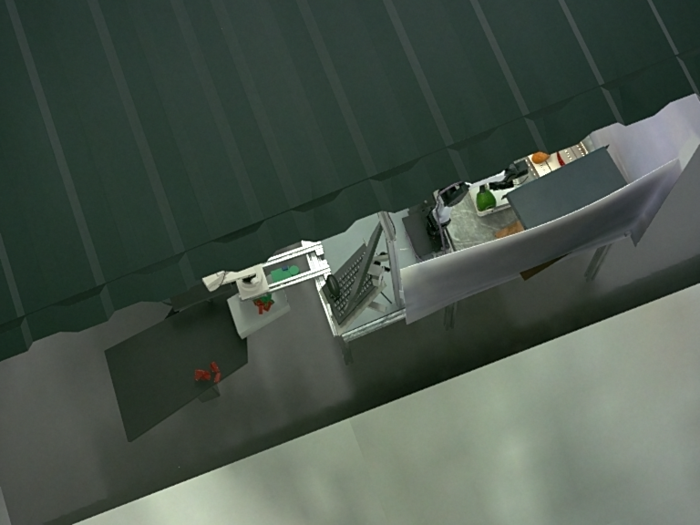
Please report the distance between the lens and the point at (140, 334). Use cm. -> 491 cm
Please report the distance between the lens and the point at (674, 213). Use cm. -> 552 cm
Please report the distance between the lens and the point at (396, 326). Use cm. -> 544 cm
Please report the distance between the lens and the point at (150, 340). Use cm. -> 490 cm
